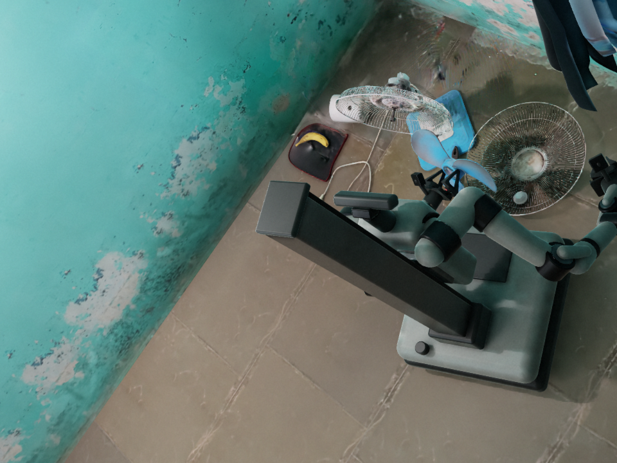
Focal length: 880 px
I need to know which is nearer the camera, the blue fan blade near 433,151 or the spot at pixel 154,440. blue fan blade near 433,151
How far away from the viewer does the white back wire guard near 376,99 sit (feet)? 9.9
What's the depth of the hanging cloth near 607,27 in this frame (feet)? 7.2
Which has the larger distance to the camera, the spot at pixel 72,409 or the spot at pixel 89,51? spot at pixel 72,409
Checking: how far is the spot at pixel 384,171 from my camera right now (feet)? 11.1
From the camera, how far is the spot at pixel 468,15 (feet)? 10.9
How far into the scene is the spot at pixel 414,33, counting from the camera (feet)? 11.6
